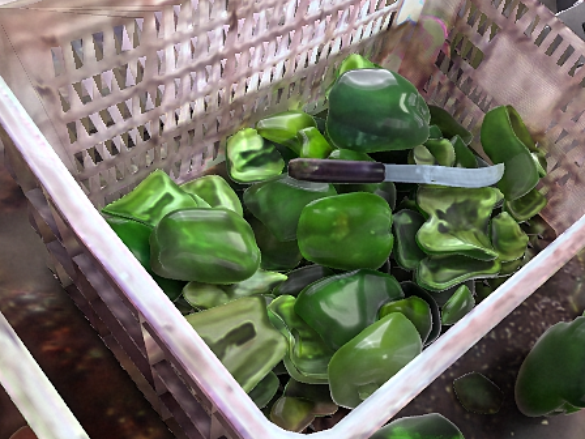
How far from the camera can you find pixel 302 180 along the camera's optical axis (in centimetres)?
60.4

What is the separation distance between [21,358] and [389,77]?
440 millimetres

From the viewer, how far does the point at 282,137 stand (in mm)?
668

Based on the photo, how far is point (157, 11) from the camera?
487mm

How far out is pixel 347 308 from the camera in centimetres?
58.0

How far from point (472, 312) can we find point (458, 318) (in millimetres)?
248

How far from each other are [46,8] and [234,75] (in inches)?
8.27

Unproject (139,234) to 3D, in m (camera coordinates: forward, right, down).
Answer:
(0.596, -0.144, 0.016)

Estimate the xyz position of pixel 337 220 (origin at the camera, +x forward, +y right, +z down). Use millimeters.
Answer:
(584, 44, 1)

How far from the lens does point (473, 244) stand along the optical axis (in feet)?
2.025

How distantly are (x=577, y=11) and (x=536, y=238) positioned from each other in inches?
10.35

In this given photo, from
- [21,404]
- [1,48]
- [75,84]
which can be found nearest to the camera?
[21,404]

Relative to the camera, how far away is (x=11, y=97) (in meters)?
0.369

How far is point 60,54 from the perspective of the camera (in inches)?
18.13

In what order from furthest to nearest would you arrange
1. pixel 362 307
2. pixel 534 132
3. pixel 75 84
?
pixel 534 132 > pixel 362 307 > pixel 75 84

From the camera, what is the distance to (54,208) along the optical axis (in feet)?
1.236

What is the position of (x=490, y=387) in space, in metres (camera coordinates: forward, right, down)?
(0.612, 0.207, 0.175)

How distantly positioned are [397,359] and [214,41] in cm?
31.8

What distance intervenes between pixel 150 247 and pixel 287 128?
19.7 centimetres

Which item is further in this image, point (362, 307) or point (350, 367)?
point (362, 307)

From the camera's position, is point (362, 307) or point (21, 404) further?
point (362, 307)

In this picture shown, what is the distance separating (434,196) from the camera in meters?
0.634

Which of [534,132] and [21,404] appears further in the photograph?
[534,132]
